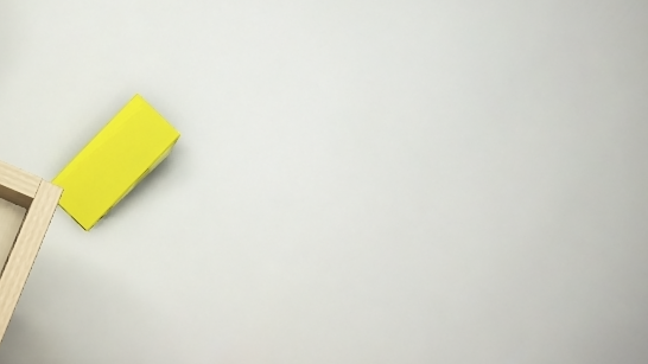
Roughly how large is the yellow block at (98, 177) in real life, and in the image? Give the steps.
True size: about 6.4 cm
Endpoints: (65, 211), (161, 115)
Size in the image = sqrt((161 - 65)^2 + (211 - 115)^2) = 136 px
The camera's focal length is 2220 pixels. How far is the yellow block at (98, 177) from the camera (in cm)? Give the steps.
Distance from the camera = focal length * true size / size in the image = 2220 * 6.4 / 136 = 104.5 cm
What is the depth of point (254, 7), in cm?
112.0
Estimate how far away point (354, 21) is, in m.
1.133
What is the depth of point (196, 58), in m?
1.099
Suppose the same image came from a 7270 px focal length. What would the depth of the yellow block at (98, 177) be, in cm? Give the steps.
Distance from the camera = focal length * true size / size in the image = 7270 * 6.4 / 136 = 342.1 cm
